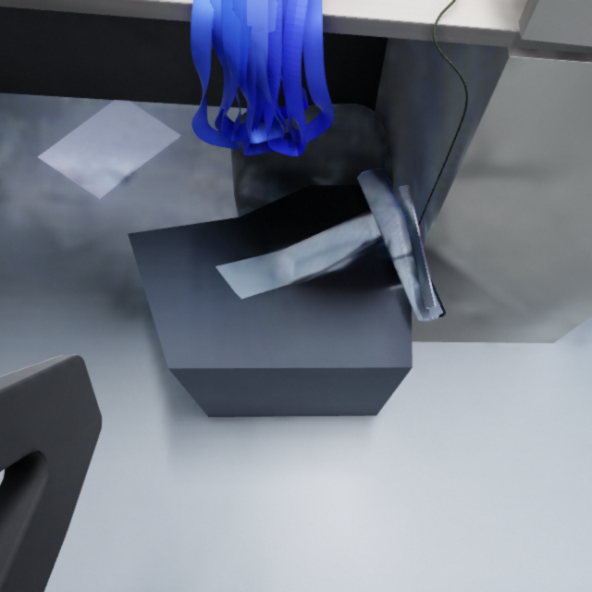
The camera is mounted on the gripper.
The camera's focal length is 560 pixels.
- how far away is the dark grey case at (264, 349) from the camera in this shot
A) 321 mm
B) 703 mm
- B
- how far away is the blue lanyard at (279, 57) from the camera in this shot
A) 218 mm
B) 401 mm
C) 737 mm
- B
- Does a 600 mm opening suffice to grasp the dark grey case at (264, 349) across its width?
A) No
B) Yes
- B
